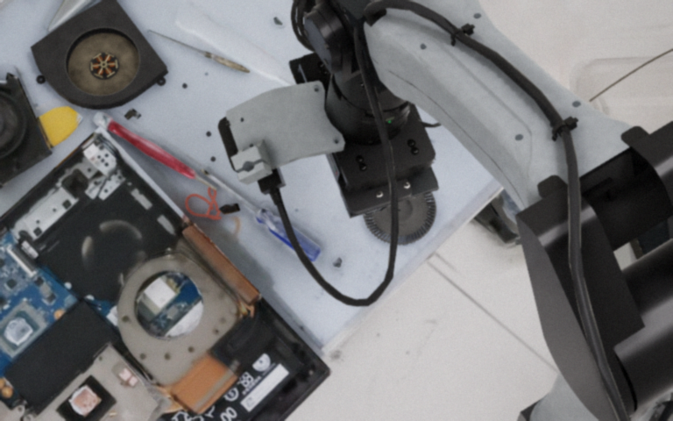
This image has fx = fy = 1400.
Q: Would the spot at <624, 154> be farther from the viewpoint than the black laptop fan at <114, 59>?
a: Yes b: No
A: b
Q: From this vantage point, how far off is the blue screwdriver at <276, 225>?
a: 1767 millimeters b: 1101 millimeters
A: b
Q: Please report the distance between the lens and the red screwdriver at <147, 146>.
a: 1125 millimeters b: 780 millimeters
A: a
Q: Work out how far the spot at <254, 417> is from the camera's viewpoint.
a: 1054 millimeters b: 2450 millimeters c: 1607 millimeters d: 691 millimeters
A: a
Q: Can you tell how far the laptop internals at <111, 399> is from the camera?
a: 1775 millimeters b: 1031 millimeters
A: b
